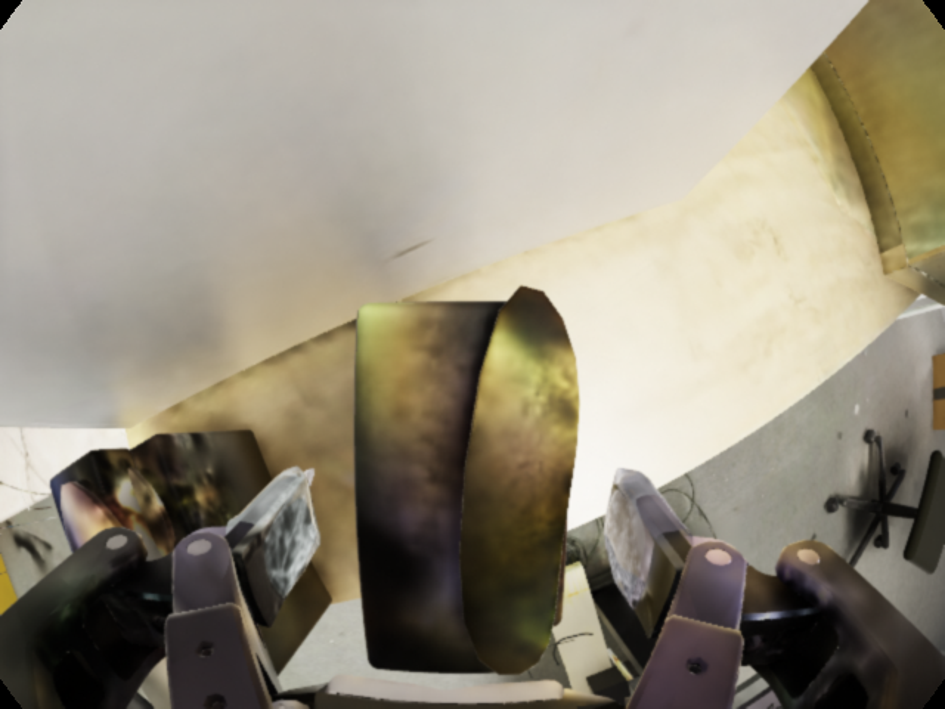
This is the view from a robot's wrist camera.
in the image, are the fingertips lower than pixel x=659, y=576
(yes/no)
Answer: No
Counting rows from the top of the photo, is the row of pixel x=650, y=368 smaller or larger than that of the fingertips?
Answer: Smaller
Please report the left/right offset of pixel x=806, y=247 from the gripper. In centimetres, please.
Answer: right 30.9
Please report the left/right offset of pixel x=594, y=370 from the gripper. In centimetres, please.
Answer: right 8.1
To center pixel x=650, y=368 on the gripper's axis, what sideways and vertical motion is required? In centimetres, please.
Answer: right 12.1, up 1.0
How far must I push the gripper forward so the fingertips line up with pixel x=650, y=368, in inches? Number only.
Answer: 5.3
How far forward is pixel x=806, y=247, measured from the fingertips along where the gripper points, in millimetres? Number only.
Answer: 168
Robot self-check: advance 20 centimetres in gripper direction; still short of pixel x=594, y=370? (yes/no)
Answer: No
